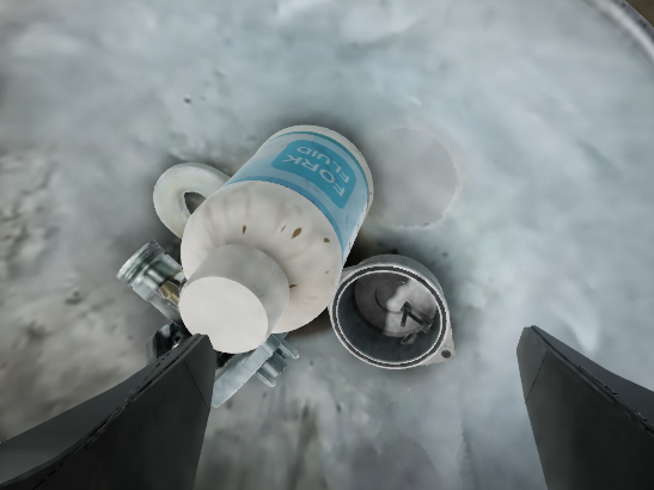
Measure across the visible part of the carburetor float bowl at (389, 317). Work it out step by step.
True span: about 5.6 cm
Edge pixels: (331, 322), (446, 302)
Span in pixels = sqrt((446 - 331)^2 + (322 - 302)^2) = 117 px
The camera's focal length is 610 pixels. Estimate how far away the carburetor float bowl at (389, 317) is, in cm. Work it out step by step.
Distance from the camera = focal length * true span / span in pixels = 610 * 5.6 / 117 = 29.2 cm
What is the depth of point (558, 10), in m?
0.16
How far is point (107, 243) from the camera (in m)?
0.29
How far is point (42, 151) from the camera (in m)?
0.25
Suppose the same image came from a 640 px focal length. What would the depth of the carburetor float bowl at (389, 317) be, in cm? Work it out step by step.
Distance from the camera = focal length * true span / span in pixels = 640 * 5.6 / 117 = 30.6 cm
